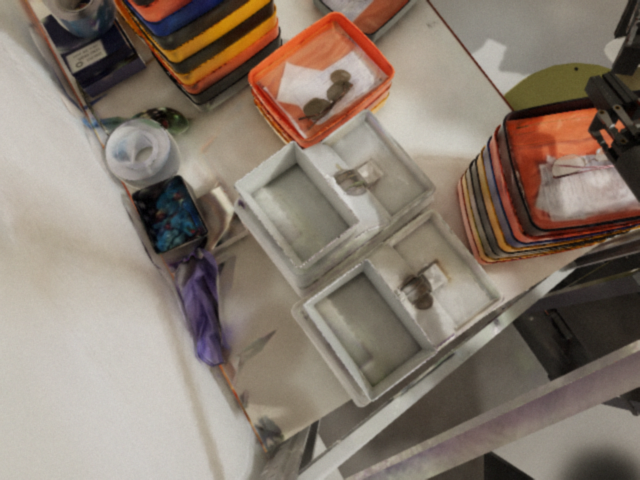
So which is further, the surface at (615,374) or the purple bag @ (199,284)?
purple bag @ (199,284)

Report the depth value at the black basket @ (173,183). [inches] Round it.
36

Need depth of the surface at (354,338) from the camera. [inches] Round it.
29

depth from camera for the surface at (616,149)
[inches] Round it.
22

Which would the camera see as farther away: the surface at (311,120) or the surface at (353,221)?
surface at (311,120)

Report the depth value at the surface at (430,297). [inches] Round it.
31

